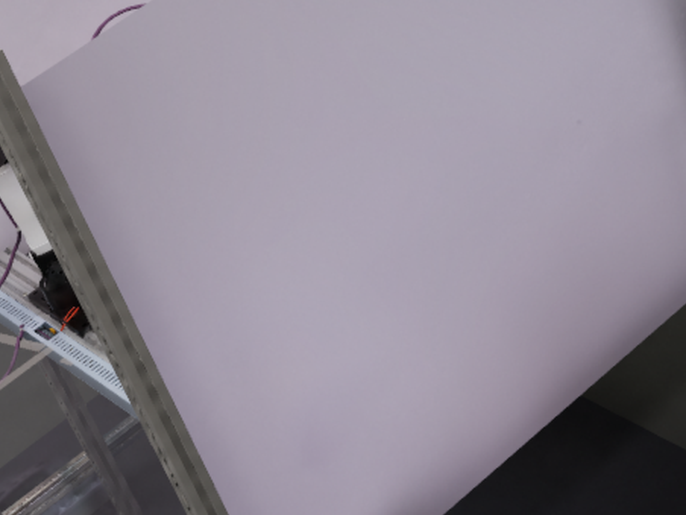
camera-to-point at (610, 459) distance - 12.1 ft
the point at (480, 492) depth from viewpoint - 12.3 ft
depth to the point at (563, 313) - 9.1 ft
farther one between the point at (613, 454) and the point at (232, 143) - the point at (613, 454)
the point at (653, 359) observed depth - 12.8 ft
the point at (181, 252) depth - 7.4 ft
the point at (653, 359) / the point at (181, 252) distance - 6.1 ft
